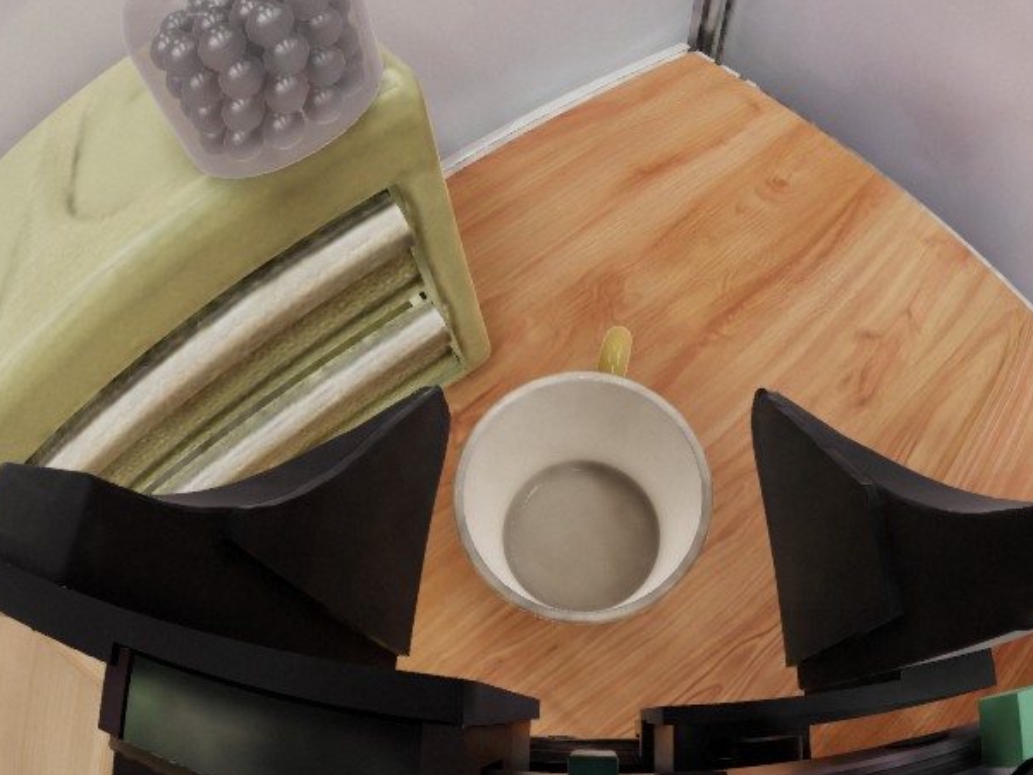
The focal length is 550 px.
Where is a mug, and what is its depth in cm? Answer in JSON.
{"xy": [542, 533], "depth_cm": 24.4}
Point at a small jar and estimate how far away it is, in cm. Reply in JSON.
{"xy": [226, 83], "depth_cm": 8.4}
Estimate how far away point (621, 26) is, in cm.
39.9
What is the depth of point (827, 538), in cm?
9.8
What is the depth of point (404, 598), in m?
0.117
